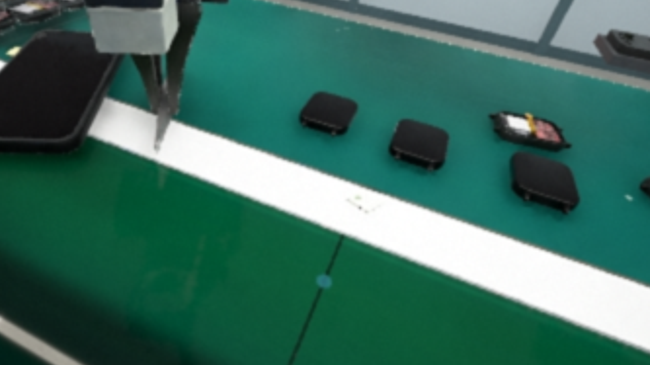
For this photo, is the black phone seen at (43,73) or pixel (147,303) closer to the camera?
pixel (147,303)
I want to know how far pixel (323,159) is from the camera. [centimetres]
approx. 26 centimetres
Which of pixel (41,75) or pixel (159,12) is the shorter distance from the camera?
pixel (159,12)
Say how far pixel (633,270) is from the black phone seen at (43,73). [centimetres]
approx. 39 centimetres
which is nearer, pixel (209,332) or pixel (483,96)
pixel (209,332)
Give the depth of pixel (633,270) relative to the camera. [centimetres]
approx. 24 centimetres
